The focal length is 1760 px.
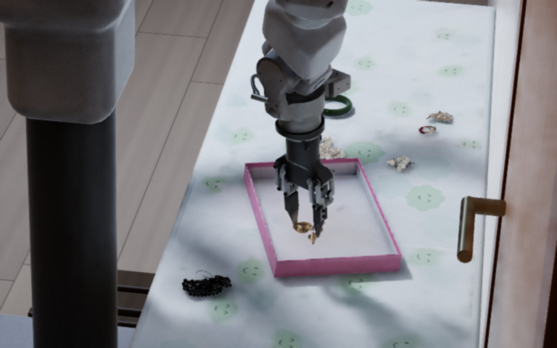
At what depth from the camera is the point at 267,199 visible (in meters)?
2.854

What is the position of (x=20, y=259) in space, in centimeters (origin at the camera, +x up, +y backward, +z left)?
(-17.7, -365.5, 53.6)

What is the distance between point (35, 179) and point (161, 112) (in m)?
1.750

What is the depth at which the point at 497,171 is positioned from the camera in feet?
8.002

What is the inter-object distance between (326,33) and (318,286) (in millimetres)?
504

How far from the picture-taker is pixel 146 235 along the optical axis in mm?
3759

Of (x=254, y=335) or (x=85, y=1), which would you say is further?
(x=254, y=335)

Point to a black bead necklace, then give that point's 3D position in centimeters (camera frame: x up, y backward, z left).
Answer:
(199, 289), at (-17.1, -259.3, 11.6)

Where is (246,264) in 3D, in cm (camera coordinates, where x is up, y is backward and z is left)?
(-13.9, -267.7, 4.8)

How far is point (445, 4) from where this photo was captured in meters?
3.595

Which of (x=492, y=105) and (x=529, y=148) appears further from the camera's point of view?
(x=492, y=105)

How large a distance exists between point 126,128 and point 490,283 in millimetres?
2260

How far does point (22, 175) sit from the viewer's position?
397.1 cm

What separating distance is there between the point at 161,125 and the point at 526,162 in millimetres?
2761

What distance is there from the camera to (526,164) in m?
1.490

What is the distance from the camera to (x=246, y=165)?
2.892 metres

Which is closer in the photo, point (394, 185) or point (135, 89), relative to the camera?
point (394, 185)

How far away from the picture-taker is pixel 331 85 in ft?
8.375
